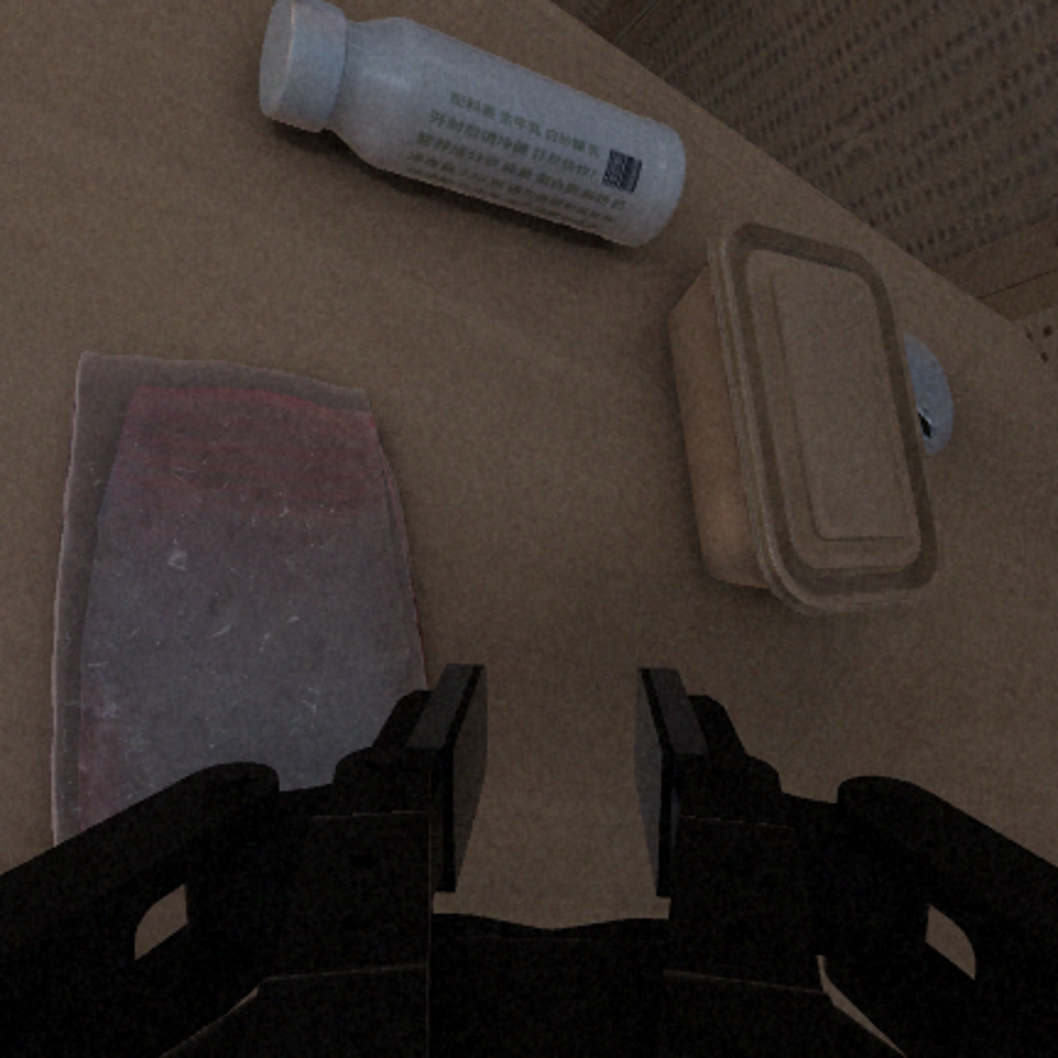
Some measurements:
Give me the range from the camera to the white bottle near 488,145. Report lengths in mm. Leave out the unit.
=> 322
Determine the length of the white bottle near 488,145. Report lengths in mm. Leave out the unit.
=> 144
